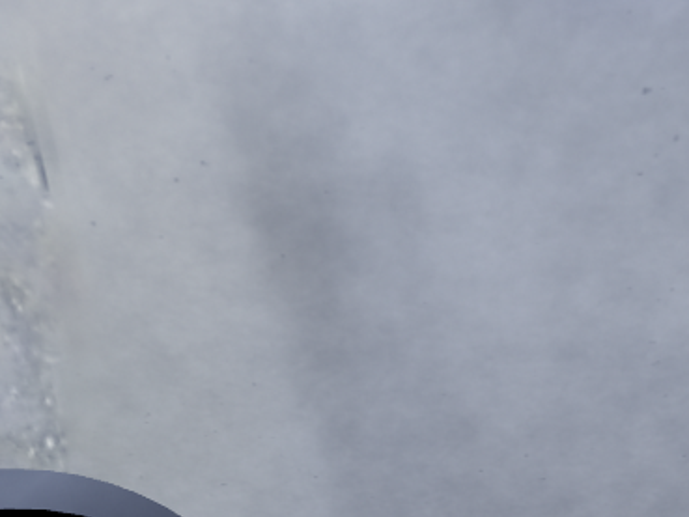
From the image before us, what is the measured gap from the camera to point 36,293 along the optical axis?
98.3 centimetres

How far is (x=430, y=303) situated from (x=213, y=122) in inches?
11.67

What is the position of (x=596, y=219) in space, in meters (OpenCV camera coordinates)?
(0.251, -0.039, 0.888)

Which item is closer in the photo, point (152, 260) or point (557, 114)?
point (557, 114)

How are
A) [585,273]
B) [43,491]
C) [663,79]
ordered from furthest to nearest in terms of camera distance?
[585,273]
[663,79]
[43,491]

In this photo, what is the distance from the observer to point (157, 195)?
90.5cm

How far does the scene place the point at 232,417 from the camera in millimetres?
1064

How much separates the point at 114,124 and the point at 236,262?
18.7cm

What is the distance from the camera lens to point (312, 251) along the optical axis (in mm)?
930

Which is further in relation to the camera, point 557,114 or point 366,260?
point 366,260

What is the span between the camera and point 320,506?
44.81 inches

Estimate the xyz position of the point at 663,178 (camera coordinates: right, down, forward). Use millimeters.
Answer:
(309, -78, 858)

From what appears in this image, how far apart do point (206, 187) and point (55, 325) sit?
256 millimetres

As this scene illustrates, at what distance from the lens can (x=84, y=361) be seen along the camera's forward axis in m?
1.031

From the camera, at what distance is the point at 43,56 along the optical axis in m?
0.832

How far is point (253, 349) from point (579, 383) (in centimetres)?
36.7

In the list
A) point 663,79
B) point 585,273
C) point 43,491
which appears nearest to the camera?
point 43,491

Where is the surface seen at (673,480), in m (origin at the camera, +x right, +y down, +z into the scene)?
(0.395, 0.267, 1.077)

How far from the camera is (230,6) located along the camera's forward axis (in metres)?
0.794

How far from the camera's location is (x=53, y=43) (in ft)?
2.706

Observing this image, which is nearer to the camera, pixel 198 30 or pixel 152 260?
pixel 198 30

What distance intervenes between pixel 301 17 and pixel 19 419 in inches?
23.89

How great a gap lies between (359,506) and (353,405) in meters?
0.167
